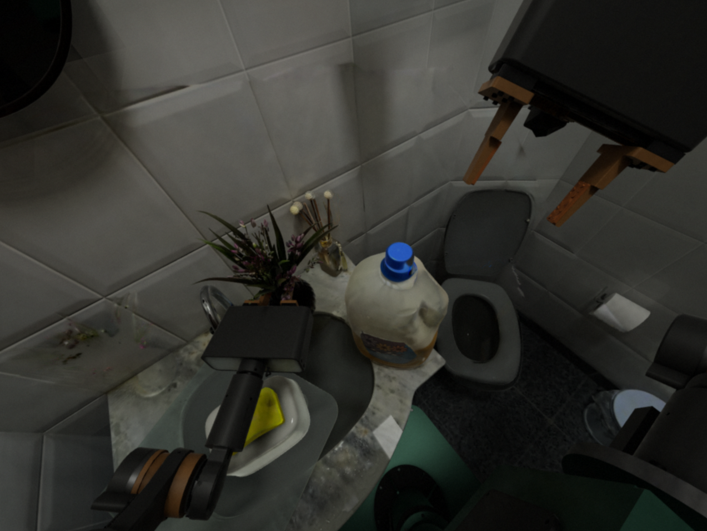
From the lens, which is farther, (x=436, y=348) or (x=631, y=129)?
(x=436, y=348)

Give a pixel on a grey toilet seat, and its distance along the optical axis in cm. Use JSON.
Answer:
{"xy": [499, 374], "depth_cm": 95.4}

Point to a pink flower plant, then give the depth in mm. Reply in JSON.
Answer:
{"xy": [277, 271], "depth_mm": 401}

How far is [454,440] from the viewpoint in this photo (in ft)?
3.841

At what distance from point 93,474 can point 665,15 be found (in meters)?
1.162

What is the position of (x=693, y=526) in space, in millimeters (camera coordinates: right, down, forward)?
(234, 180, 174)

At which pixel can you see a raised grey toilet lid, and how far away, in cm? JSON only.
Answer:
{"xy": [489, 229], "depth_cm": 107.9}

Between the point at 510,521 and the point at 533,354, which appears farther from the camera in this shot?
the point at 533,354

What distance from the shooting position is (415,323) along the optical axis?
0.440 m

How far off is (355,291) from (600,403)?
1.355m

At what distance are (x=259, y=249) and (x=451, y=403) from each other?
1289 millimetres

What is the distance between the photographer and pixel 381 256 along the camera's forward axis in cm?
43.7

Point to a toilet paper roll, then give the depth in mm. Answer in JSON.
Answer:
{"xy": [616, 304], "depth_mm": 899}

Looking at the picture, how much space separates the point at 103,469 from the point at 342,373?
665 mm

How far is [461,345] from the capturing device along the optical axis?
1267 millimetres

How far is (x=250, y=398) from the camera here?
315mm

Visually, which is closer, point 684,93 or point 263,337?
point 684,93

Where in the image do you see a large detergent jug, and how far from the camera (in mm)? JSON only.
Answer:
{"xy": [387, 321], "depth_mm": 406}

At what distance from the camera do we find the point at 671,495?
0.175 metres

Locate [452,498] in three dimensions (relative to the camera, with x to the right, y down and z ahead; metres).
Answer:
(0.343, 0.809, 0.874)

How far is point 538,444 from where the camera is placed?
1.134 m

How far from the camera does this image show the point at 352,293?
1.396 feet
